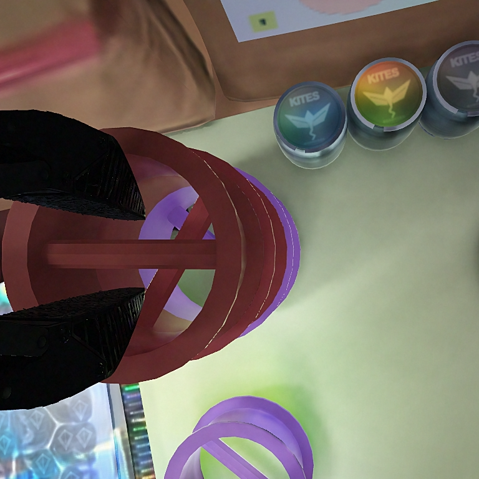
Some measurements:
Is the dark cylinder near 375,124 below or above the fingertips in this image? Above.
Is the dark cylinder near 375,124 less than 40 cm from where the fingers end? Yep.
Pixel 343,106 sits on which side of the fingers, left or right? right
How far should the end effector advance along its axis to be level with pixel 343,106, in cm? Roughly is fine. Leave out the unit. 12
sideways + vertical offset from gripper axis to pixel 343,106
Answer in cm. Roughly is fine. 10 right and 11 up
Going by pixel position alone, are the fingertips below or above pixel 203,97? Below.
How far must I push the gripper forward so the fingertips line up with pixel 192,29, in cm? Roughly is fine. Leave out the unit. 12
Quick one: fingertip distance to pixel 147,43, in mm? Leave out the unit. 138
